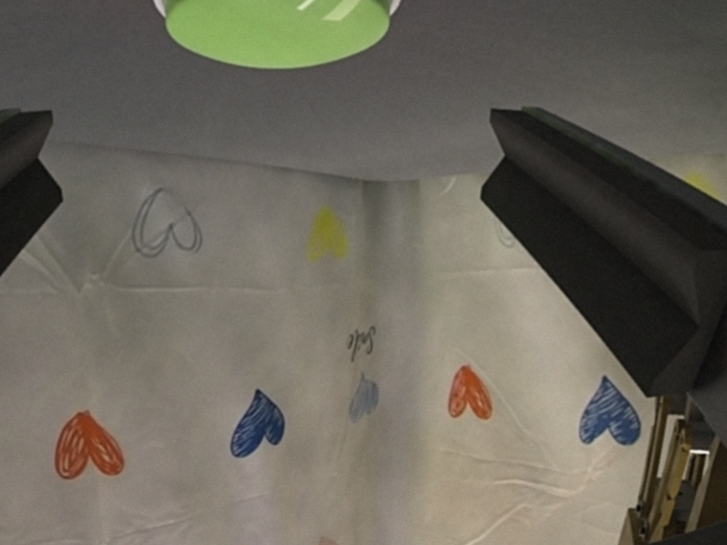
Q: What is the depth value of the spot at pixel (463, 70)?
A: 301 mm
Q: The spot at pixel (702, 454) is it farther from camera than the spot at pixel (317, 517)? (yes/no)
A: no
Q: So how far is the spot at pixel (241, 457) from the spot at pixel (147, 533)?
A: 138 mm
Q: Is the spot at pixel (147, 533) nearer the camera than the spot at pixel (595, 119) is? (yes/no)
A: no
